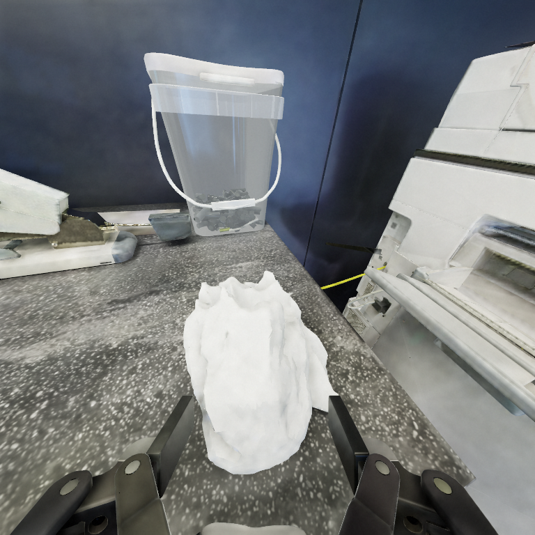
Relative to where the gripper currently aims, the clear plastic bucket near <207, 125> lies 3.2 inches left and 11.1 inches up.
Measured sideways from the fingers, the position of pixel <6, 411> is 8.0 inches left.
The fingertips would draw even with the stapler near <33, 203> after a forward move of 4.7 inches.
For the fingers to line up with the stapler near <33, 203>, the hand should shift 11.7 inches left.
Along the tool axis, the clear plastic bucket near <207, 125> sits beyond the tool tip by 5.9 inches.
The sideways and vertical offset from the gripper's axis to pixel <26, 262> is 13.1 inches left and 3.5 inches up.
Relative to the jaws, the side-to-side position of pixel <54, 426> is 6.3 inches left.
